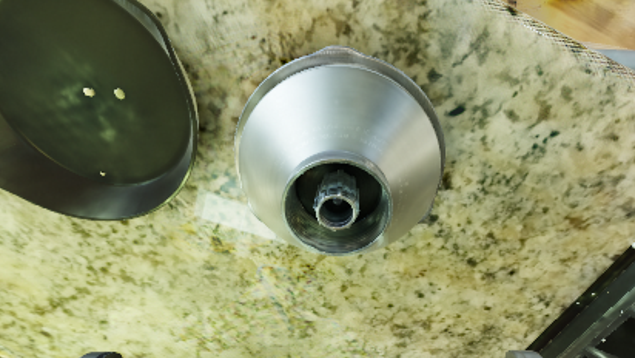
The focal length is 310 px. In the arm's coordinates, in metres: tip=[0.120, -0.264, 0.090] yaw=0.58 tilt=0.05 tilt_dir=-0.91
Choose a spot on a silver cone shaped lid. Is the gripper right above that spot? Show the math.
Silver cone shaped lid: pixel (310, 133)
Going straight down, the gripper lands at: (335, 192)
Gap right in the image ≈ -0.012 m
Gap up in the image ≈ 0.029 m
Image right, in the arm's axes = (cos(yaw), sin(yaw)) = (cos(0.58), sin(0.58)) = (0.836, 0.548)
Image up, in the arm's axes = (-sin(yaw), cos(yaw)) = (-0.548, 0.836)
Move = gap right × image right + gap up × image up = -0.012 × (0.836, 0.548) + 0.029 × (-0.548, 0.836) = (-0.026, 0.018) m
Goal = tip + move = (0.120, -0.264) + (-0.026, 0.018) = (0.094, -0.246) m
Distance to move = √((-0.026)² + 0.018²) = 0.032 m
Lined up (within 0.02 m)? 0.032 ≥ 0.02, so no
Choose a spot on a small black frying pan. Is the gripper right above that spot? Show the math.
Small black frying pan: pixel (2, 3)
Going straight down, the gripper lands at: (335, 192)
Gap right in the image ≈ -0.194 m
Gap up in the image ≈ 0.089 m
Image right, in the arm's axes = (cos(yaw), sin(yaw)) = (cos(0.58), sin(0.58)) = (0.836, 0.548)
Image up, in the arm's axes = (-sin(yaw), cos(yaw)) = (-0.548, 0.836)
Move = gap right × image right + gap up × image up = -0.194 × (0.836, 0.548) + 0.089 × (-0.548, 0.836) = (-0.211, -0.032) m
Goal = tip + move = (0.120, -0.264) + (-0.211, -0.032) = (-0.091, -0.296) m
Distance to move = √((-0.211)² + (-0.032)²) = 0.213 m
Lined up (within 0.02 m)? 0.213 ≥ 0.02, so no
